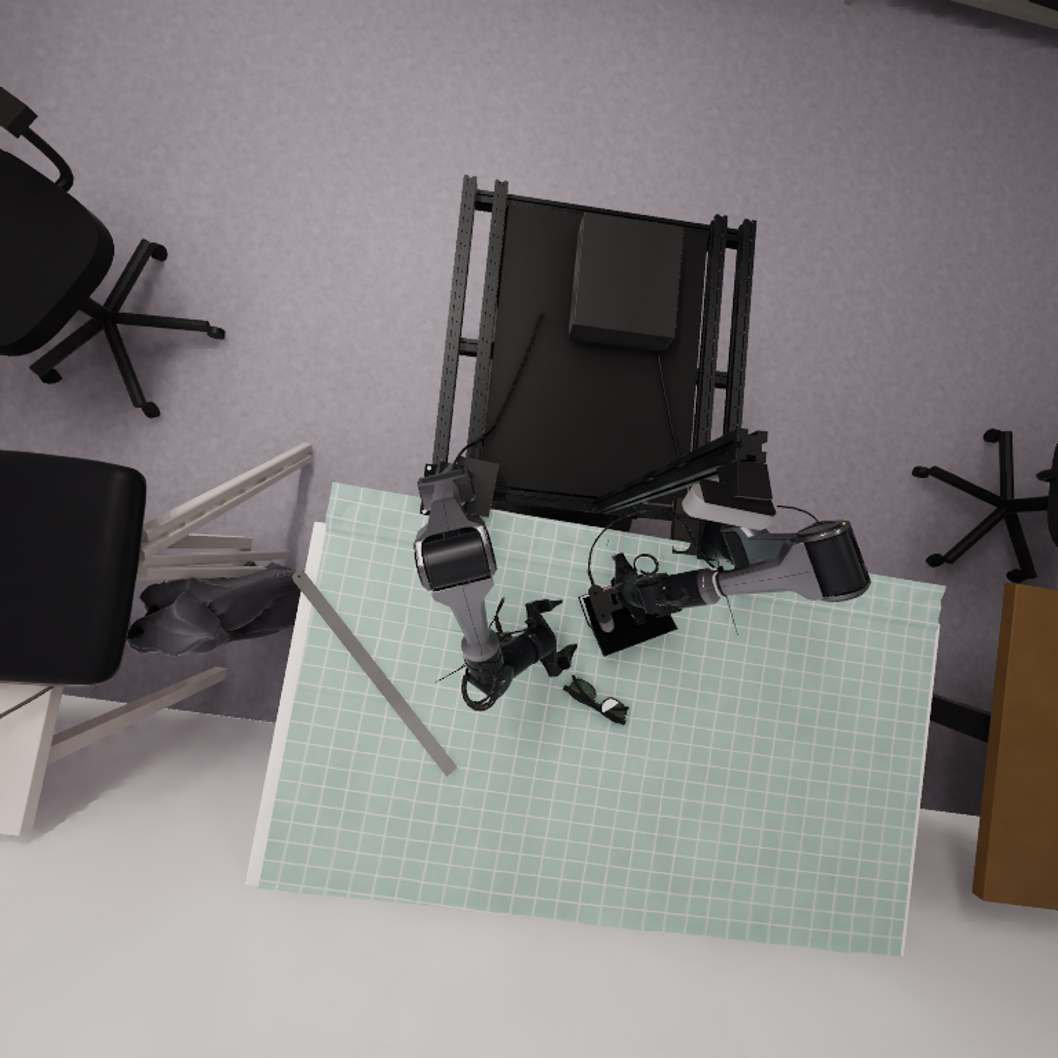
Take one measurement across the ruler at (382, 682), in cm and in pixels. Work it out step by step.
Physical size ≈ 53.4 cm
Opposite edges: (295, 571), (451, 771)
Size in pixels = sqrt((451 - 295)^2 + (771 - 571)^2) = 254 px
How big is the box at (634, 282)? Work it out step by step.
Physical size ≈ 23.6 cm
Opposite edges: (574, 277), (679, 287)
Size in pixels = sqrt((679 - 574)^2 + (287 - 277)^2) = 105 px
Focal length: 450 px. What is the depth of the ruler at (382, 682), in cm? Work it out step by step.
Distance from the camera = focal length * physical size / size in pixels = 450 * 53.4 / 254 = 94.6 cm
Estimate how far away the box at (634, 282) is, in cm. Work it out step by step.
Distance from the camera = focal length * physical size / size in pixels = 450 * 23.6 / 105 = 101.1 cm
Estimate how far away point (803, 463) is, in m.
1.84
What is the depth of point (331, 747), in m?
0.94
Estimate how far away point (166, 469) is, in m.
1.65
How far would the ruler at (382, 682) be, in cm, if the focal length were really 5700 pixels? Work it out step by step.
Distance from the camera = focal length * physical size / size in pixels = 5700 * 53.4 / 254 = 1198.3 cm
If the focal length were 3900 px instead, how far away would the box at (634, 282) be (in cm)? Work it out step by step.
Distance from the camera = focal length * physical size / size in pixels = 3900 * 23.6 / 105 = 876.6 cm
